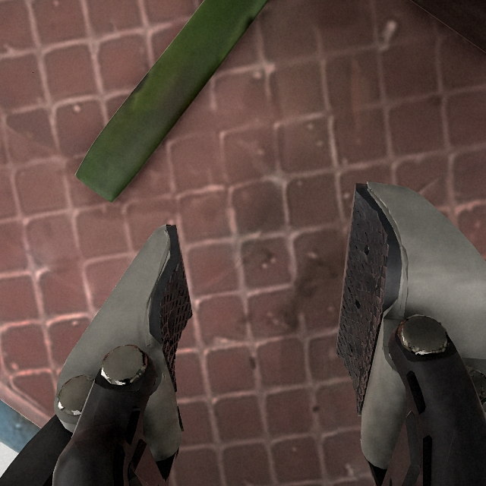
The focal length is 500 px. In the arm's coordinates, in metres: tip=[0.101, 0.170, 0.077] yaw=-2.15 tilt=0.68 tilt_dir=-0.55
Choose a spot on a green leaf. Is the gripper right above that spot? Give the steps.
Green leaf: pixel (176, 83)
Going straight down, the gripper lands at: (266, 210)
Error right in the picture ~ -0.035 m
Error up in the picture ~ 0.054 m
Picture right, in the arm's axes = (cos(yaw), sin(yaw)) = (cos(-2.15), sin(-2.15)) = (-0.547, -0.837)
Picture up, in the arm's axes = (-sin(yaw), cos(yaw)) = (0.837, -0.547)
Move = error right * picture right + error up * picture up = -0.035 * (-0.547, -0.837) + 0.054 * (0.837, -0.547) = (0.064, 0.000) m
New position = tip + move = (0.101, 0.170) + (0.064, 0.000) = (0.165, 0.170) m
Length of the move = sqrt(0.064**2 + 0.000**2) = 0.064 m
Lined up (within 0.02 m)? 0.064 >= 0.02, so no
